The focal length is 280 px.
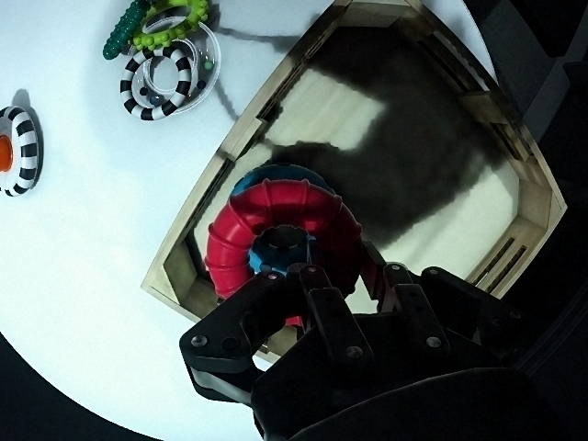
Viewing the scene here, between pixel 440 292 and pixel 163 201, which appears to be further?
pixel 163 201

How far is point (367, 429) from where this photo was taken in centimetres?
3.5

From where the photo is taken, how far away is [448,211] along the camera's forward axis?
0.24 meters

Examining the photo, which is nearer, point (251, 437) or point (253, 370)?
point (253, 370)

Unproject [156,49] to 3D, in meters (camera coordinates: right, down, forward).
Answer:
(-0.101, -0.126, 0.160)

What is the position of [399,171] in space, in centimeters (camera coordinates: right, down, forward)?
(9.0, -4.2, 22.3)

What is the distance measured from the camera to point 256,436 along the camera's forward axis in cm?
37.2

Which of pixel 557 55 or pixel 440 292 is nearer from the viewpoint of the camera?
pixel 440 292

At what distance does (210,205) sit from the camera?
0.758 ft

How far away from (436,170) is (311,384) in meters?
0.22

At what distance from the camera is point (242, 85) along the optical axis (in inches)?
7.90

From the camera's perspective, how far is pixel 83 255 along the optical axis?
250 mm

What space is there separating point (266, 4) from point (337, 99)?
0.10 metres

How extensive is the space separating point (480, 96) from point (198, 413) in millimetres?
529

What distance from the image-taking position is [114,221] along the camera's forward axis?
237mm

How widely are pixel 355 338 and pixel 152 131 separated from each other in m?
0.22

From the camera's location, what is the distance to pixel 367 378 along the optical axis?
6.8cm
